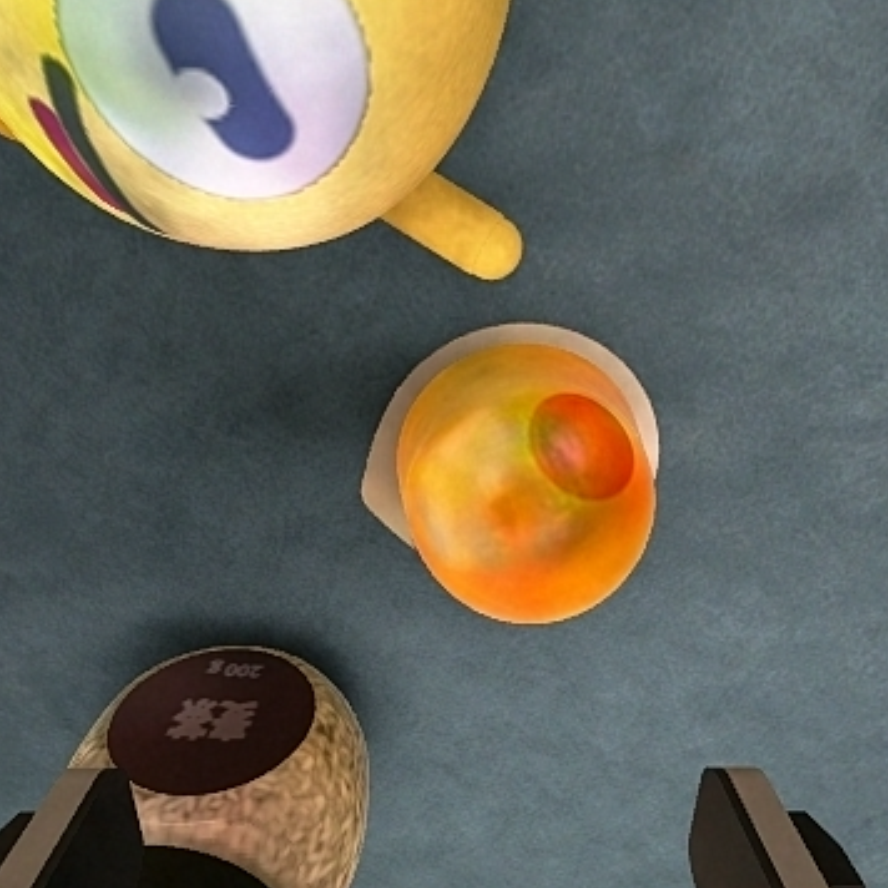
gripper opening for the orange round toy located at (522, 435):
86 mm.
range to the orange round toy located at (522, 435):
156 mm.
